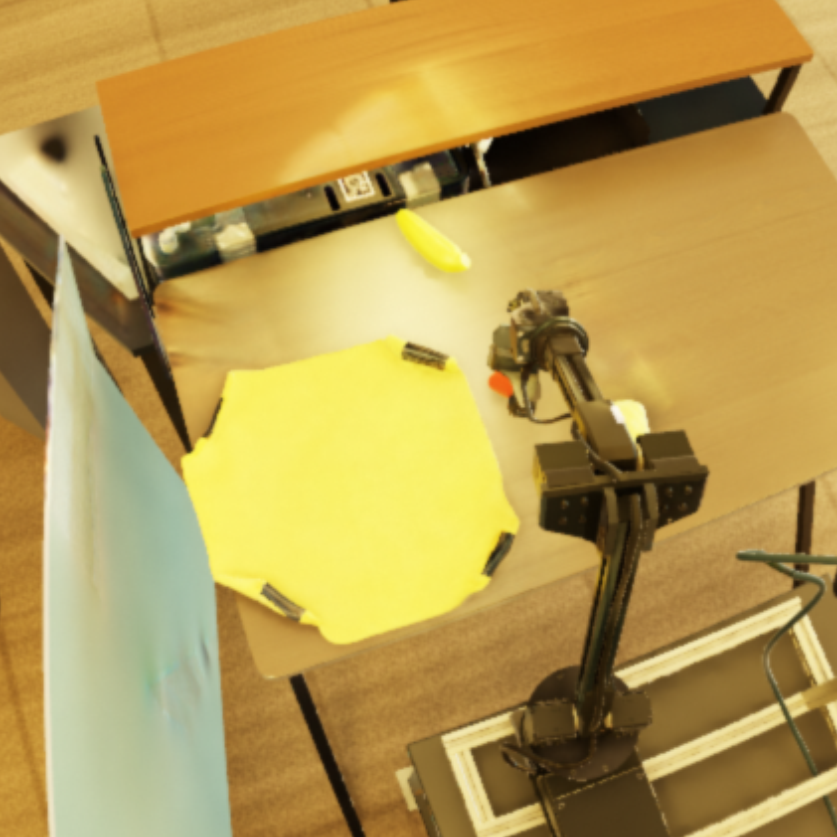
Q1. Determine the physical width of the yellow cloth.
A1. It's about 11.8 inches across.

